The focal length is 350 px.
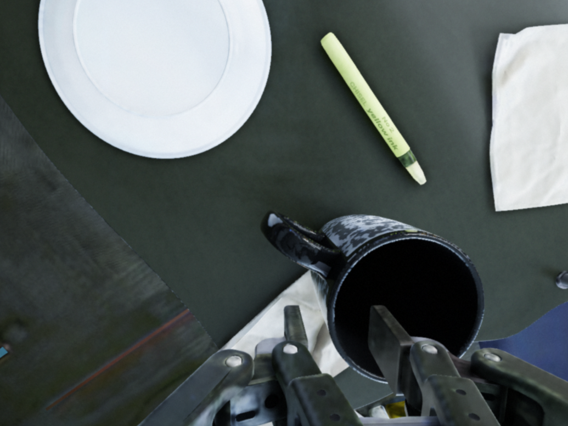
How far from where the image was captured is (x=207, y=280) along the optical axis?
339mm

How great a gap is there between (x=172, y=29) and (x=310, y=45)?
11.6 centimetres

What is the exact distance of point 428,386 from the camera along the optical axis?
0.310ft

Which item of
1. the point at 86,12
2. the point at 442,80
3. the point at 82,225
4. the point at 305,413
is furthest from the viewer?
the point at 82,225

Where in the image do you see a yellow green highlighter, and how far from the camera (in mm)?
[351, 69], 309 mm

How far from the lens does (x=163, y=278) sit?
13.26 inches

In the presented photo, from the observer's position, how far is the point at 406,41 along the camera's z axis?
32.1 cm

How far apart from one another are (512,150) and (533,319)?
0.180 meters

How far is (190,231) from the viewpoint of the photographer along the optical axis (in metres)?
0.333

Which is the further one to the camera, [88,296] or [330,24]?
[88,296]

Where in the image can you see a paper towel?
(561, 148)

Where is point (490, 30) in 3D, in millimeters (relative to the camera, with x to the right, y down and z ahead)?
(186, -164, 324)

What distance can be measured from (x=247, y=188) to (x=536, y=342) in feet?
2.110

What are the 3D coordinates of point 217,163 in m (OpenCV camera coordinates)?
(-0.060, -0.045, 0.326)

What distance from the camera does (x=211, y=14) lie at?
0.299 meters

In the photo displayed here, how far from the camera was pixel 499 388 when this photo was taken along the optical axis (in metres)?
0.108

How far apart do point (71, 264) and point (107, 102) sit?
0.885 meters

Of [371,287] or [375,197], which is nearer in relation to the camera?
[371,287]

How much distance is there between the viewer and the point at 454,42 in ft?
1.062
